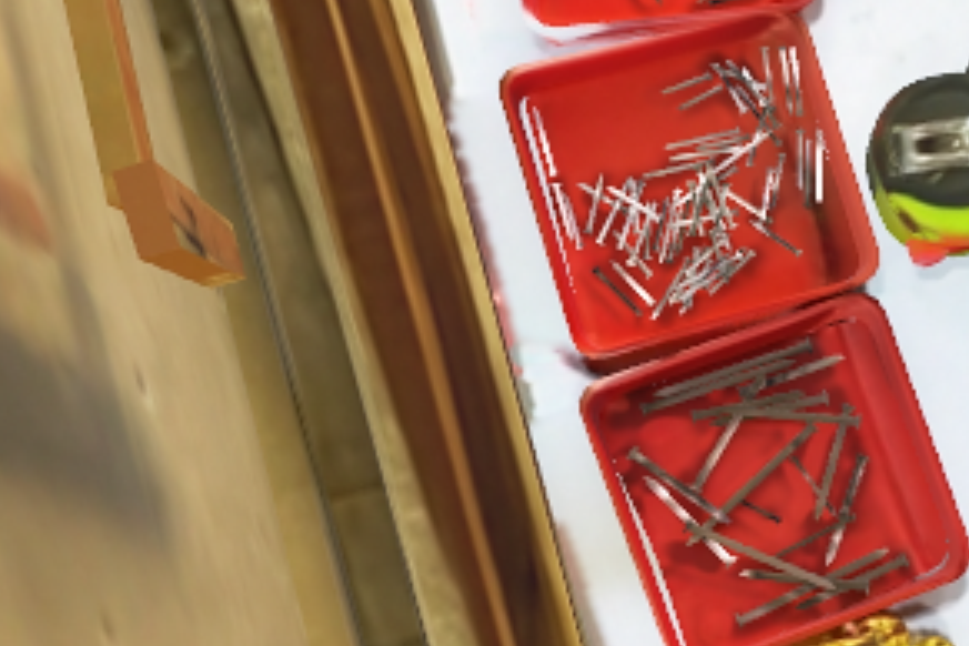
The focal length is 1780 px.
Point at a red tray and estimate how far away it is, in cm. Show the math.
Pixel: (614, 118)
Edge pixels: (536, 219), (842, 131)
Span in the image = √((842 − 536)² + (219 − 131)²) = 318 px
Physical span ≈ 11.8 cm
Depth = focal length × physical span ÷ span in the image = 1780 × 11.8 ÷ 318 = 66.1 cm
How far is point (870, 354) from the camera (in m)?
0.659
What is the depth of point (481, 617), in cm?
63.8
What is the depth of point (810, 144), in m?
0.672
